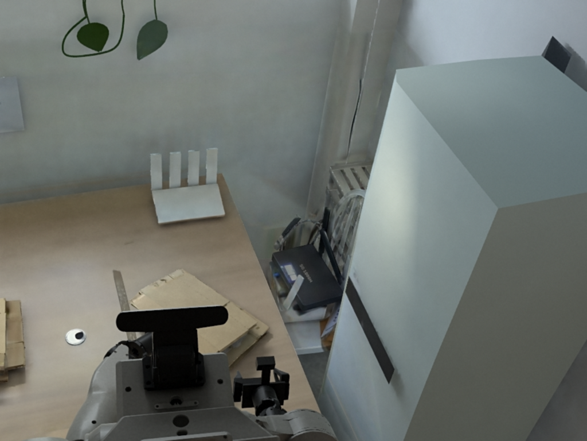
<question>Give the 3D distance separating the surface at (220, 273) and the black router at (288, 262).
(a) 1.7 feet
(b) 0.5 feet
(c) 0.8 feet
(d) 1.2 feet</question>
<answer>d</answer>
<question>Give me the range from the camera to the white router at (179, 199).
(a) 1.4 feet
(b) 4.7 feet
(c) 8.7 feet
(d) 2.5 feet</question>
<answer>c</answer>
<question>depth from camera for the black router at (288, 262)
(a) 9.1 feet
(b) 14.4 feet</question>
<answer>a</answer>
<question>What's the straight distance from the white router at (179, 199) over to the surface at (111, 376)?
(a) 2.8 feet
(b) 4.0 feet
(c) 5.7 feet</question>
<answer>a</answer>
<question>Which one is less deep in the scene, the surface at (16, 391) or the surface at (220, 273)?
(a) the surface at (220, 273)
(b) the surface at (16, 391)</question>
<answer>b</answer>
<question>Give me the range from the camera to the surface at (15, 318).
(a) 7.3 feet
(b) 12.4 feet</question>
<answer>a</answer>
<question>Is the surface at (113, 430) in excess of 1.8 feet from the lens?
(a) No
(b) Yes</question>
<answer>b</answer>
